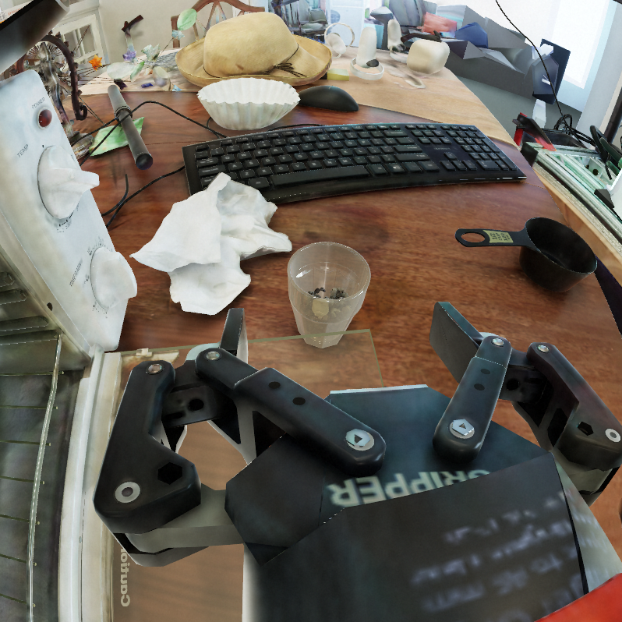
In gripper terms, how much left/right and up/down until the tool tip points at the black cup at x=549, y=239, in cm? Use signs: + is left and down.
[-27.0, -1.6]
you're the gripper. is the white crumpled paper towel at x=200, y=277 less than 20 centimetres from your fingertips? True or false?
true
Robot, is the black keyboard at x=326, y=148 under 64 centimetres from your finger tips? True or false?
true
